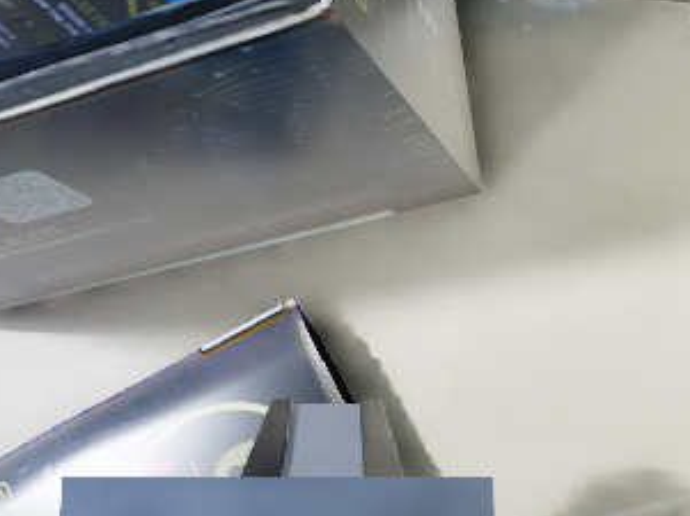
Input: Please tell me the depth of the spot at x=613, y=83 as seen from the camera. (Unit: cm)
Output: Around 24.6 cm.
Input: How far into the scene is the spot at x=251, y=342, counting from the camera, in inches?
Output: It's about 10.0 in away.
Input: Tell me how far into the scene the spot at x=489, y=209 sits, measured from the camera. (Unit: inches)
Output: Its depth is about 9.8 in.
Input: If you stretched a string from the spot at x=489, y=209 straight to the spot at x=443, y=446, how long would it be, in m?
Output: approx 0.059 m
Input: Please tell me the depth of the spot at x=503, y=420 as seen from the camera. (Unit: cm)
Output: The camera is 23.2 cm from the spot at x=503, y=420.
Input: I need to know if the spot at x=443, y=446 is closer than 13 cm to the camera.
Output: No
